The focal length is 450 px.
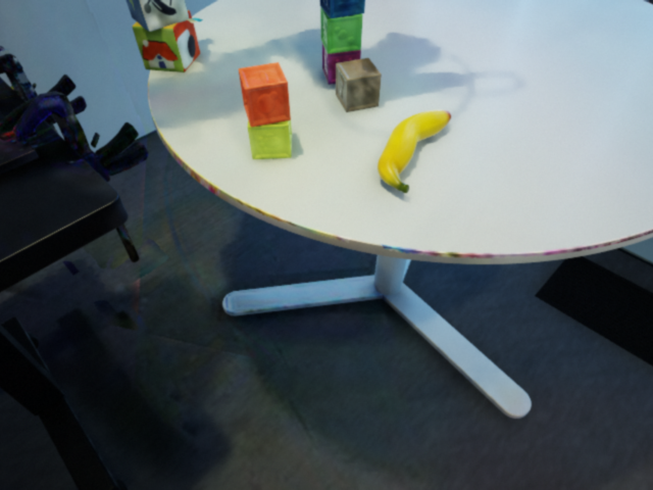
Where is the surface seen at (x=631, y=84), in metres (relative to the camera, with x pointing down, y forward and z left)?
(-0.253, 0.734, -0.479)

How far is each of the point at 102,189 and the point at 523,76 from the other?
0.669 meters

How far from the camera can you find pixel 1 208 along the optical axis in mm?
524

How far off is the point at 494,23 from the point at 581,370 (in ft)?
2.886

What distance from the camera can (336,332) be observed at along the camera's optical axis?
1284mm

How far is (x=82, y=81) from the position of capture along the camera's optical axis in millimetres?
1632

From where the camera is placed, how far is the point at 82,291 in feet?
4.554

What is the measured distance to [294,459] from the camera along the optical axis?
1057 mm

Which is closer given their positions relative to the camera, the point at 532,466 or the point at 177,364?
the point at 532,466

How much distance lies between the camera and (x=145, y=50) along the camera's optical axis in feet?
2.535

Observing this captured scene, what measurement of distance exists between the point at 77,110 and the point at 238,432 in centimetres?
80.0

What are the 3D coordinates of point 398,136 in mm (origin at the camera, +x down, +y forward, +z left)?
(-140, 587, -92)

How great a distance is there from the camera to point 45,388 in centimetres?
97.5

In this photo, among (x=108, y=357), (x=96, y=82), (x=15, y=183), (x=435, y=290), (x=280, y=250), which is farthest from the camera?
(x=96, y=82)

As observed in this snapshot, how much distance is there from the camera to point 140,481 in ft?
3.366

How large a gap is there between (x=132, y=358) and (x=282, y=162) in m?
0.889

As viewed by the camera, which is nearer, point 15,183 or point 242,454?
point 15,183
